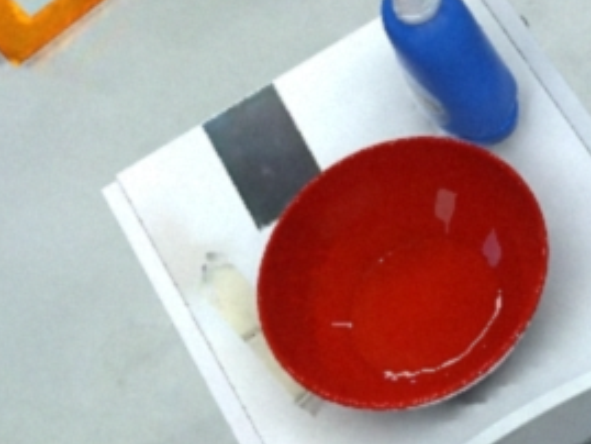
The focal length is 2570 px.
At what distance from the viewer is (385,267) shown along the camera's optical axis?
1408 millimetres

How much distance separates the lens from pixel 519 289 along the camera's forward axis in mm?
1359

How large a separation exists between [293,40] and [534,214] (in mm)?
1222

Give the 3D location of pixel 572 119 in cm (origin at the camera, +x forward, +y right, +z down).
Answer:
(141.7, 15.2, -5.6)

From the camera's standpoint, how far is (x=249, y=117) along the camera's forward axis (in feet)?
4.894

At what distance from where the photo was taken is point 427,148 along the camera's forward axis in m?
1.384

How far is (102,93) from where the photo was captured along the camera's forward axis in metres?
2.586

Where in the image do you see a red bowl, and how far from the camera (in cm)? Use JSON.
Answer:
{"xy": [466, 245], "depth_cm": 139.6}

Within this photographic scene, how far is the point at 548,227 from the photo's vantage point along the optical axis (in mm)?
1390

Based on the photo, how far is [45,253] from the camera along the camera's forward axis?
2512 mm

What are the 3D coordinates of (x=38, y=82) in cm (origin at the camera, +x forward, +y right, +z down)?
(262.0, -26.1, -14.2)

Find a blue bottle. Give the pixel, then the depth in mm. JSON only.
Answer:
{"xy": [453, 91], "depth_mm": 1377}

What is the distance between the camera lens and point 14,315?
97.98 inches
